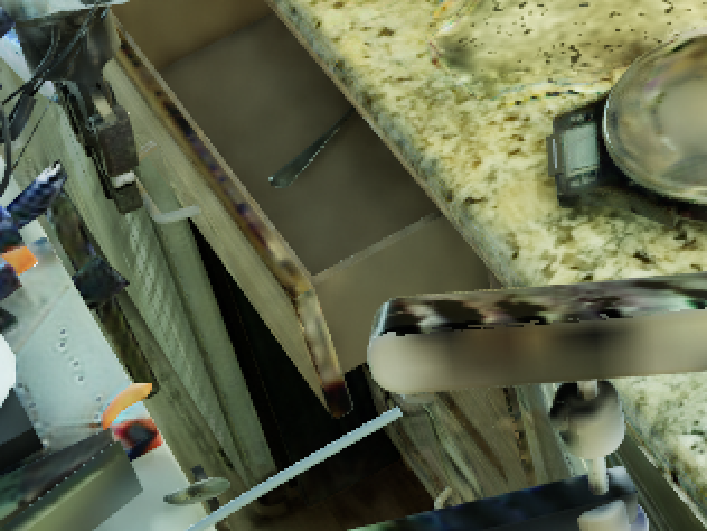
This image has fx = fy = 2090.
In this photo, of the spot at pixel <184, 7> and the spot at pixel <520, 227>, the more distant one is the spot at pixel <184, 7>.
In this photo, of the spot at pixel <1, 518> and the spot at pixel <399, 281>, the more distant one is the spot at pixel <399, 281>.
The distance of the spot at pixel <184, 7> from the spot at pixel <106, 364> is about 0.50 m.
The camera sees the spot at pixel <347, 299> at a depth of 1.54 m.
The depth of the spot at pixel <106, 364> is 1.44 m.
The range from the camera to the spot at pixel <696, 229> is 1.35 m.
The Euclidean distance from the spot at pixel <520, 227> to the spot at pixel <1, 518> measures 0.39 m.
